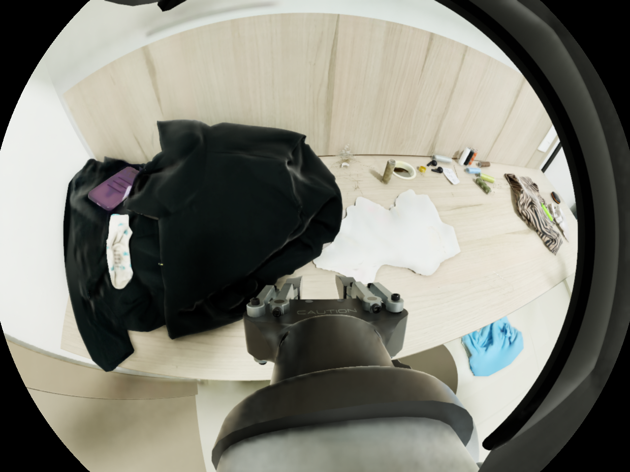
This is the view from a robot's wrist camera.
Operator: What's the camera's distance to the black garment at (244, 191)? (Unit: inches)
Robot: ~11.9 inches.
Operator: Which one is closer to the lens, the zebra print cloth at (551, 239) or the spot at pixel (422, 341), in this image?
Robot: The spot at pixel (422, 341).
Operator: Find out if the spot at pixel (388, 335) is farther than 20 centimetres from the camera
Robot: No.
